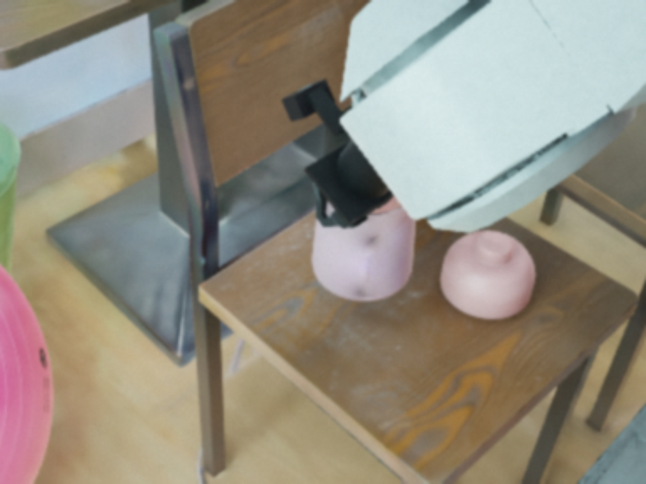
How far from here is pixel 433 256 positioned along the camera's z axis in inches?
49.82

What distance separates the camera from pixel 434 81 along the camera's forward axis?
39.0cm

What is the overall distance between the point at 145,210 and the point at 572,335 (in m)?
0.89

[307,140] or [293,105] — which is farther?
[307,140]

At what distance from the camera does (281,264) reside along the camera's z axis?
1.24 metres

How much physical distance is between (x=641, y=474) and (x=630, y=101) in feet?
3.30

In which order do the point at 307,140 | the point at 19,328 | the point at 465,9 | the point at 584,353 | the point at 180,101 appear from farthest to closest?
the point at 307,140 > the point at 19,328 > the point at 584,353 > the point at 180,101 > the point at 465,9

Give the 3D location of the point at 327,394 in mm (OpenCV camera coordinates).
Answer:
(4, 164, 1103)

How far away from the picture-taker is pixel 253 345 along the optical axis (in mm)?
1173

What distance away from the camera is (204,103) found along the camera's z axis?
3.529ft

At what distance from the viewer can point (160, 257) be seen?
5.750 feet

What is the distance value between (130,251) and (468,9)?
56.40 inches

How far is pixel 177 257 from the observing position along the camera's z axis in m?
1.75

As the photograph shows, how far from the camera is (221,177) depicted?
1.14 metres

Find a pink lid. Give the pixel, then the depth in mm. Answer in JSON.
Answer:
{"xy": [492, 279], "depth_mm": 1167}

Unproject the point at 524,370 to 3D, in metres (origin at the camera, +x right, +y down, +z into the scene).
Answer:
(0.222, 0.143, 1.142)

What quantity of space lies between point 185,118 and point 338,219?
215mm

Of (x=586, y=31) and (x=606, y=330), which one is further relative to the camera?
(x=606, y=330)
